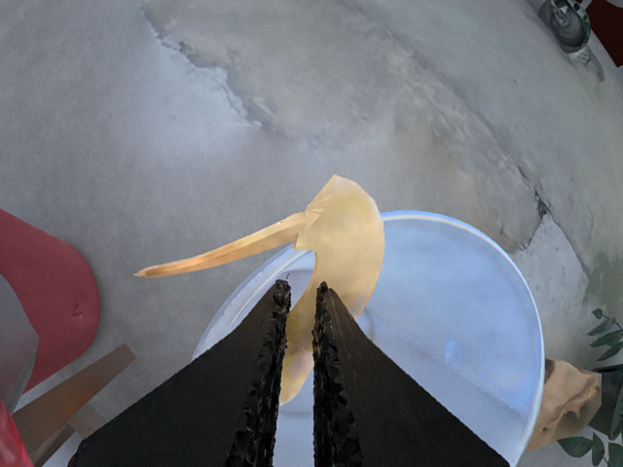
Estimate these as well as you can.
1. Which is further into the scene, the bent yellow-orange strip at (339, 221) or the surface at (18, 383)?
The surface at (18, 383).
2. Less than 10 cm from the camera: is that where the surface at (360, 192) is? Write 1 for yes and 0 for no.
1
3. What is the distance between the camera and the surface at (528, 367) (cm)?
About 22.1 cm.
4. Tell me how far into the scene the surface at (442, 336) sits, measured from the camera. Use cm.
About 34.7 cm.
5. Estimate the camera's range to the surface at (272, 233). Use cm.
About 7.9 cm.
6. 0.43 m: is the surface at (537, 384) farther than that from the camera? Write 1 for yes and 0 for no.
0
